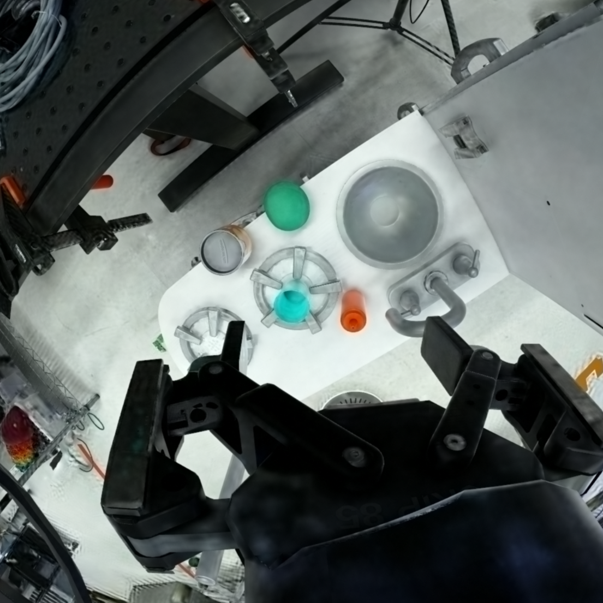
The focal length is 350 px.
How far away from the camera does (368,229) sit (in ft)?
1.81

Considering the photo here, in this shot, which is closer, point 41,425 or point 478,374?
point 478,374

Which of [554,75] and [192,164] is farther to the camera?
[192,164]

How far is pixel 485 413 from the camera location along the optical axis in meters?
0.08

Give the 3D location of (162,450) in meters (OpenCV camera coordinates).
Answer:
(-0.039, 0.042, 0.086)

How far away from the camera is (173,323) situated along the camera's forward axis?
1.887ft

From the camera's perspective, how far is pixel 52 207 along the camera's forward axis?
26.0cm

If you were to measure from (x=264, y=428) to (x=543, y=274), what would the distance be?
0.43 metres

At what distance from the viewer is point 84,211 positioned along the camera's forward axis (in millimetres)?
328

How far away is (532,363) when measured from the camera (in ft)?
0.36

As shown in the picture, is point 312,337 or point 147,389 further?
point 312,337

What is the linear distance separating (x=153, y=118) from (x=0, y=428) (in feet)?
5.04

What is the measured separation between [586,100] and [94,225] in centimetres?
45.5

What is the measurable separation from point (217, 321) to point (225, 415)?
0.44 meters

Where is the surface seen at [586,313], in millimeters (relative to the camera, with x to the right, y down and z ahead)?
(319, 13, 296)

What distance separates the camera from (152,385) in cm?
9.3

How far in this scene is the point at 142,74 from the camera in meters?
0.22
